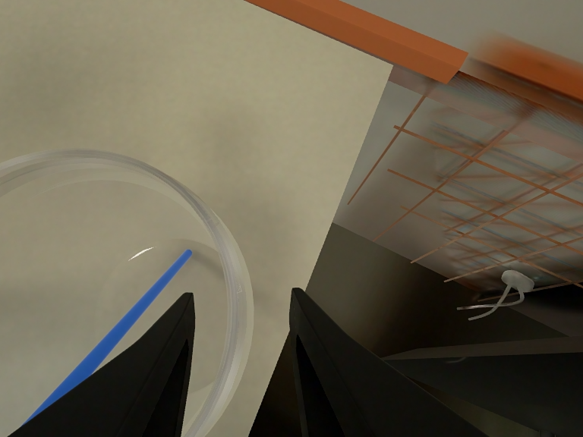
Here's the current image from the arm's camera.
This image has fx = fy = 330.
Need the left-right offset of the blue straw at [118, 331] wrt the fingertips. Answer: left: 0.062 m
how far to the spot at pixel [337, 26] from the fingertips Answer: 0.352 m
How far to the left or right of where the gripper is pointing is the spot at pixel [437, 91]? Answer: right: 0.221 m
How far the fingers are from the spot at pixel [546, 122]? Answer: 0.421 m
Tell me whether the jaws would still fall short of the spot at pixel [437, 91] once pushed 0.7 m along their axis. Answer: no
Approach-axis distance from fingertips to the blue straw at [118, 331], please. Answer: 0.034 m
